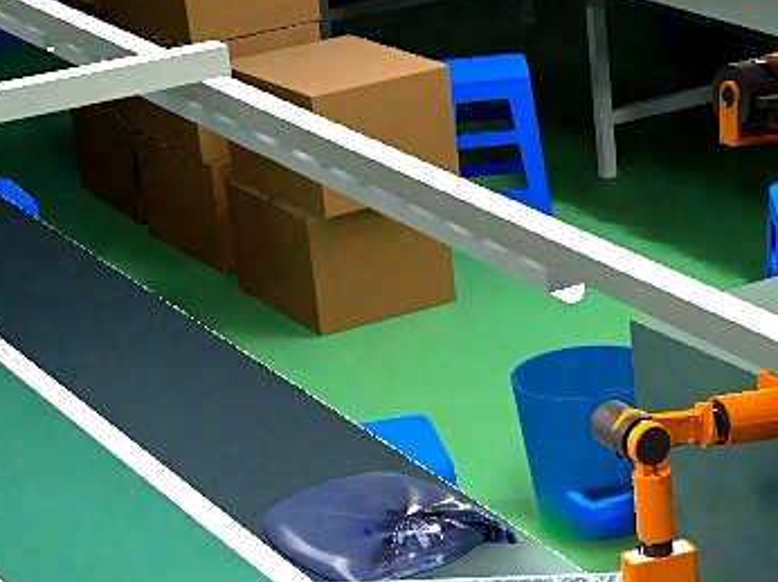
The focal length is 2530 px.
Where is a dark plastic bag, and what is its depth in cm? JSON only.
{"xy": [322, 522], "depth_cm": 353.7}
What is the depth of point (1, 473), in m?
3.87
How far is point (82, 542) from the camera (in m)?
3.60
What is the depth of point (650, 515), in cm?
287.2
